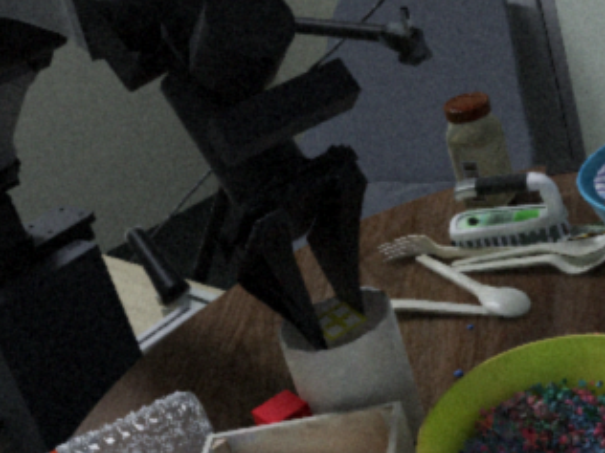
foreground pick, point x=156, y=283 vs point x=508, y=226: point x=508, y=226
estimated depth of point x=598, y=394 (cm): 75.6
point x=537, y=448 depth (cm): 73.3
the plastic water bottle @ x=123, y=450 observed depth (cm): 82.3
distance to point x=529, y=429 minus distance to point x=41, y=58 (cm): -29.2
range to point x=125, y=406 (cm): 98.5
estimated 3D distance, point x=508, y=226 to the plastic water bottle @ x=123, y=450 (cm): 37.7
